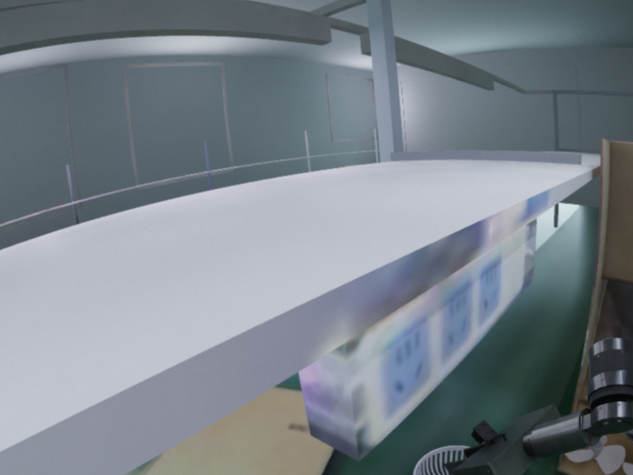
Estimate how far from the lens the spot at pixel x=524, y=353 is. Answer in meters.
The spot at pixel x=524, y=353 sits about 0.984 meters away.
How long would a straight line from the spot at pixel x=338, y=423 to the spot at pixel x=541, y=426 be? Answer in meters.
About 0.402 meters.
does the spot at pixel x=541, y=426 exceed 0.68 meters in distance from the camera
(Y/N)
N.
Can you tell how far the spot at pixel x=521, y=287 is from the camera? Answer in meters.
Maybe 0.269 meters.
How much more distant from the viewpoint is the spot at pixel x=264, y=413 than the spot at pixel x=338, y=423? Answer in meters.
Roughly 0.750 meters.
